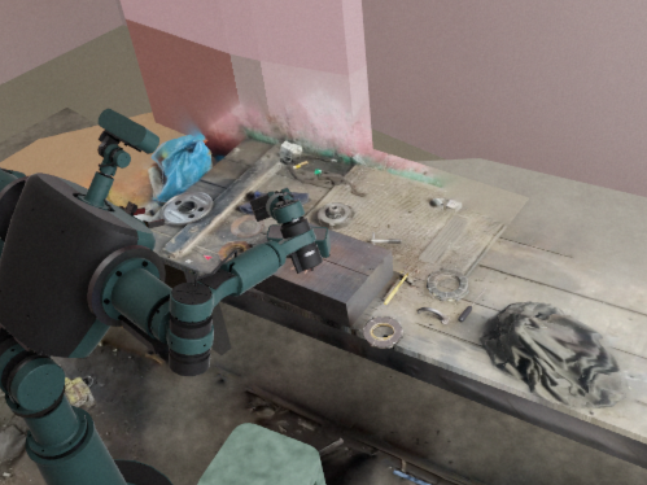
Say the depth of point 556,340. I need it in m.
1.90 m.
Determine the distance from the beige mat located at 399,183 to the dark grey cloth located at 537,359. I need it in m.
0.83 m.
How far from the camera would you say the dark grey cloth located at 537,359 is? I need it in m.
1.88 m.
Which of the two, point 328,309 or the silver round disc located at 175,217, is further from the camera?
The silver round disc located at 175,217.
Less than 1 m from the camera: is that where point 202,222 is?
No.
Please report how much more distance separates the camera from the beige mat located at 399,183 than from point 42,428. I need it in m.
0.82 m.
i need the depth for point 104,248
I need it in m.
1.47 m.
